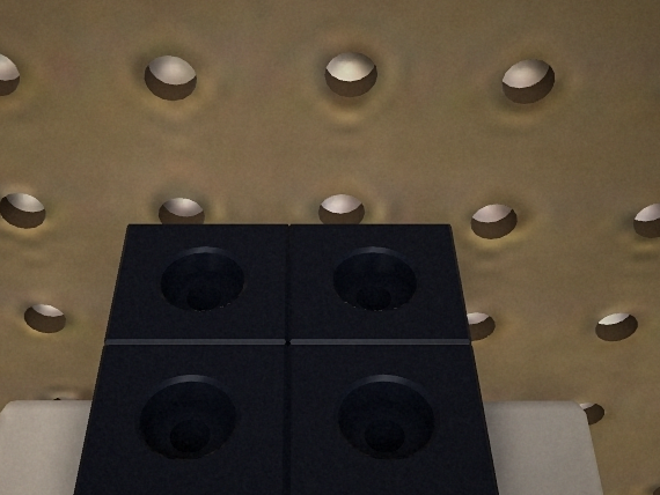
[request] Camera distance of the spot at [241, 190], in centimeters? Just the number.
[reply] 15.2
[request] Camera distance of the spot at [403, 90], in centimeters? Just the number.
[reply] 14.0
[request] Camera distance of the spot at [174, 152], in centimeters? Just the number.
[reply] 14.7
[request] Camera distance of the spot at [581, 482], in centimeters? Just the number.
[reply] 11.1
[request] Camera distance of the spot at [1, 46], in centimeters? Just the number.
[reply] 13.4
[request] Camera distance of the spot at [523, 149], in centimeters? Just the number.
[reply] 14.8
